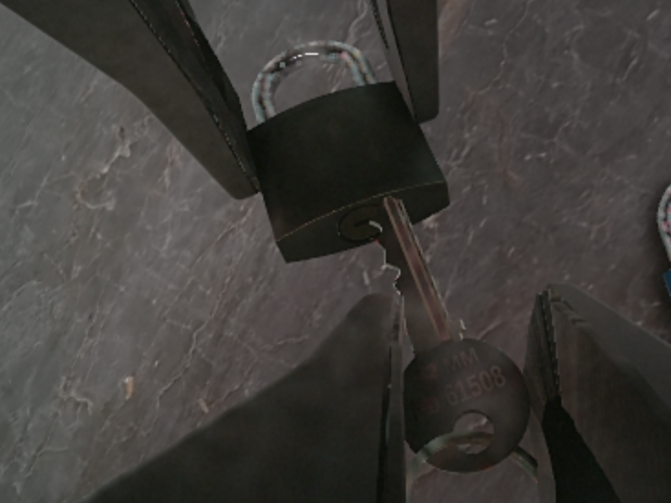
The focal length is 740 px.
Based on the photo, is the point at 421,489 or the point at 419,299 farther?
the point at 421,489

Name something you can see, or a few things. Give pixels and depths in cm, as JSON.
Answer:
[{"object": "black padlock", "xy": [311, 178], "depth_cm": 13.1}, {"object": "key", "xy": [437, 377], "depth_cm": 9.3}]

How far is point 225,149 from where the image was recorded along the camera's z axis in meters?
0.125

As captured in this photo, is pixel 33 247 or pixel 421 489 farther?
pixel 33 247

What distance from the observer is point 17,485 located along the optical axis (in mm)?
319

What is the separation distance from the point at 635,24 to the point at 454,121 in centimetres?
6.7

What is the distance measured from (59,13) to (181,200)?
0.222 m

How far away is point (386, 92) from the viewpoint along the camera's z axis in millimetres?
141

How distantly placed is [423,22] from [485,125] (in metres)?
0.141

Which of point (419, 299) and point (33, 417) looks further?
point (33, 417)

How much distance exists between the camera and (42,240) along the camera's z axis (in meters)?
0.354

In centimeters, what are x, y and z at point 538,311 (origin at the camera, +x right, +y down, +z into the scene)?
(2.5, 0.7, 9.0)

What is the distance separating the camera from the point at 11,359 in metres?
0.342

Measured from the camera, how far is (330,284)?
267mm

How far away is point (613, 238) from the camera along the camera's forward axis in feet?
0.717

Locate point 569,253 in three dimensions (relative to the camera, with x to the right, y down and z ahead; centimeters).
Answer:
(7.3, 0.1, 22.4)

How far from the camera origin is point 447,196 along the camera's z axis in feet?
0.428

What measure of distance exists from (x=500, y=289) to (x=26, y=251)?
234 millimetres
